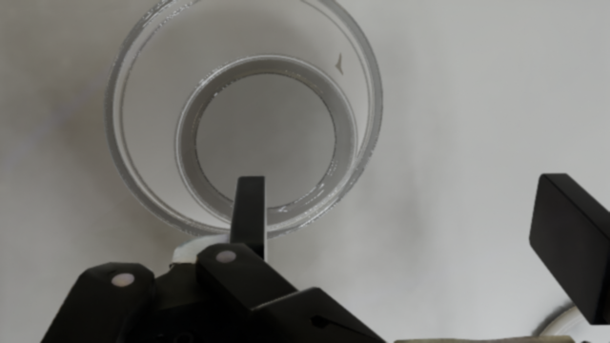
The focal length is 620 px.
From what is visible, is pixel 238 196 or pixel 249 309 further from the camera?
pixel 238 196

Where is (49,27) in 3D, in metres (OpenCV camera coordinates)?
(-0.146, -0.083, 0.356)

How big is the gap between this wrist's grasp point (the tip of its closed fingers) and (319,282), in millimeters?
155

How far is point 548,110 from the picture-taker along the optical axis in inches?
12.82

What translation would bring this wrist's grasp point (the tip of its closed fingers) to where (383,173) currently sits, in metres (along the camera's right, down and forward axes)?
(0.016, -0.006, 0.154)

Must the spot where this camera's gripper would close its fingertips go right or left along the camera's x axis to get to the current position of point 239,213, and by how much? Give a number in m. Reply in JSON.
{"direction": "left", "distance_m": 0.039}

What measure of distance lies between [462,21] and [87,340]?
29.1 cm

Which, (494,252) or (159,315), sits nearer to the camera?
(159,315)

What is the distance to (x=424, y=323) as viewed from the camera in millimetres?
311

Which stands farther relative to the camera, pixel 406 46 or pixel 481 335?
pixel 406 46

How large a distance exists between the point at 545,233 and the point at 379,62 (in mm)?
194

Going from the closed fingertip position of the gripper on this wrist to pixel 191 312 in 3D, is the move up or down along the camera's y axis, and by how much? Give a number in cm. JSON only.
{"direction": "down", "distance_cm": 1.8}

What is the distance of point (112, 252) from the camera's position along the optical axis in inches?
12.97

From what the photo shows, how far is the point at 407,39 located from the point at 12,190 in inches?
9.06

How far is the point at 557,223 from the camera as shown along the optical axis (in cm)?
15.3

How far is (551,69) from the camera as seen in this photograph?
32.9cm

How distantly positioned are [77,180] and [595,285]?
0.276m

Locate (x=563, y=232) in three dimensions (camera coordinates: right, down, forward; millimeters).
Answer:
(62, 15, 150)

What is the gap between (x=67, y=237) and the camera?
0.333m

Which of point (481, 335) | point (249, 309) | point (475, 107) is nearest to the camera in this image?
point (249, 309)

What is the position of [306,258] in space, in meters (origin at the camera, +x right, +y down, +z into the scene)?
(0.001, 0.045, 0.321)

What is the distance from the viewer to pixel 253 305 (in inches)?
4.04

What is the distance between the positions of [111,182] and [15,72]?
0.087m

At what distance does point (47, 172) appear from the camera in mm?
340

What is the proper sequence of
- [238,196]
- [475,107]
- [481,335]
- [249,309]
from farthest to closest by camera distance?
1. [475,107]
2. [481,335]
3. [238,196]
4. [249,309]

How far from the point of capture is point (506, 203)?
0.319 m

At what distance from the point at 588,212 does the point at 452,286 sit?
180 mm
